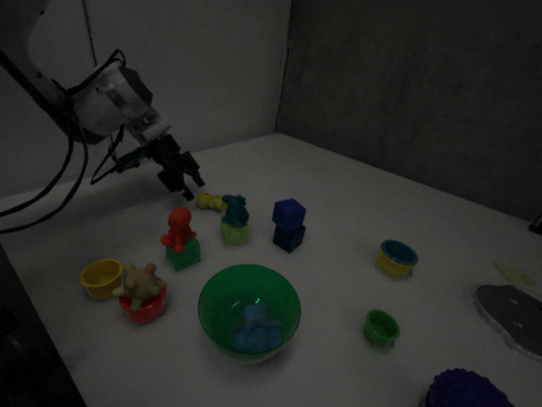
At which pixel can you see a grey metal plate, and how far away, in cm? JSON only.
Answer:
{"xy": [503, 312], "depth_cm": 50.6}

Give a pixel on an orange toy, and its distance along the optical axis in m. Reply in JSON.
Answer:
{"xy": [174, 239], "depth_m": 0.466}

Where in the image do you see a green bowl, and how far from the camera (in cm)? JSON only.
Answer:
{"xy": [226, 288], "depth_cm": 42.7}

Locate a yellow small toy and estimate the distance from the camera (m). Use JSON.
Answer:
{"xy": [208, 199], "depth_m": 0.679}

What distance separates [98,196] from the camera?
675mm

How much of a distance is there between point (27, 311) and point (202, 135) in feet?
2.73

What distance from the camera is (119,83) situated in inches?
17.92

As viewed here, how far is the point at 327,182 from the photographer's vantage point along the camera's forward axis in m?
0.96

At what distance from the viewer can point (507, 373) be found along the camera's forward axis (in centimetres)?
42.0

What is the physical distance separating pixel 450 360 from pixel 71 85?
1017 millimetres

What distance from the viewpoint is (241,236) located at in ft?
1.90

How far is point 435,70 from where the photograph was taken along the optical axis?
92.6cm

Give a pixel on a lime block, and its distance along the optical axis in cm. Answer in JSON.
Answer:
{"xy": [234, 233], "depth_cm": 56.5}

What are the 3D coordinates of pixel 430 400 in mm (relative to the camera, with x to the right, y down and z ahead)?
(201, 248, 313)

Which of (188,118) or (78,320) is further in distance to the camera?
(188,118)

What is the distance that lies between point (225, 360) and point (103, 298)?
0.780ft

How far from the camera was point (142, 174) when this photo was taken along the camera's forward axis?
0.81 metres

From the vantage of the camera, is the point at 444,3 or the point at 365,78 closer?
the point at 444,3

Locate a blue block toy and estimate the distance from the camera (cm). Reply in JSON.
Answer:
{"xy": [289, 211], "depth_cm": 54.7}

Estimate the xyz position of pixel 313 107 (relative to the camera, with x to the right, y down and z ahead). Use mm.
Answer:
(222, -501, 1271)

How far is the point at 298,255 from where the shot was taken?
0.59 m

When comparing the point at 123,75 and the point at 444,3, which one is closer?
the point at 123,75

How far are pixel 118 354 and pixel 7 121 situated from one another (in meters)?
0.60
